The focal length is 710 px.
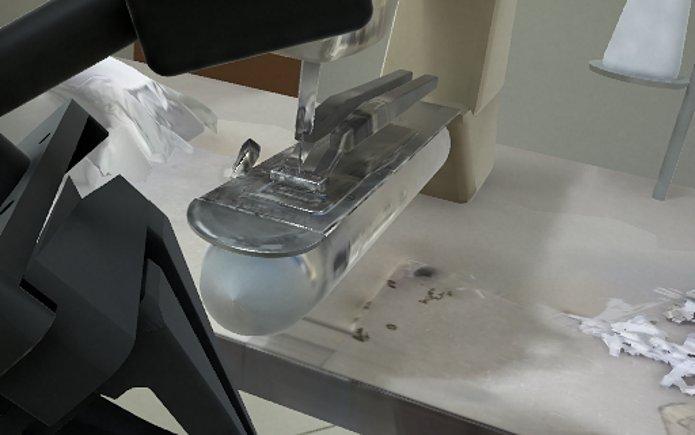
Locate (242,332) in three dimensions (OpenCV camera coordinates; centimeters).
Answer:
(-4.8, 5.2, 32.3)

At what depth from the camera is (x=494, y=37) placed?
1.873 ft

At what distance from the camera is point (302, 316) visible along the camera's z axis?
0.329 meters

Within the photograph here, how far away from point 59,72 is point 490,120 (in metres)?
0.570

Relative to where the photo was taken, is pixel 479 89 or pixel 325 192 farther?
pixel 479 89

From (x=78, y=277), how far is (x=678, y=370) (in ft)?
1.347

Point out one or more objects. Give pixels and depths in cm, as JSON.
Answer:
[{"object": "beige sewing machine", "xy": [429, 67], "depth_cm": 57.9}]

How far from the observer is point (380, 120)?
0.394 meters

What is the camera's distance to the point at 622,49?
700mm

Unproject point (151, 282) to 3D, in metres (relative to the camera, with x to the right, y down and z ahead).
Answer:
(-0.040, 0.013, 0.145)

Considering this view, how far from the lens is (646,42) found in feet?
2.248

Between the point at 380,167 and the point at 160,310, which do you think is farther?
the point at 380,167

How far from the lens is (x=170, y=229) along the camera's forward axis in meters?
0.180

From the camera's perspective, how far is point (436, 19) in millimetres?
572

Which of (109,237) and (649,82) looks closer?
(109,237)

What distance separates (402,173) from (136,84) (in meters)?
0.319

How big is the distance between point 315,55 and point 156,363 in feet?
0.628

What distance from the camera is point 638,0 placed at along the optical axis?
0.687 m
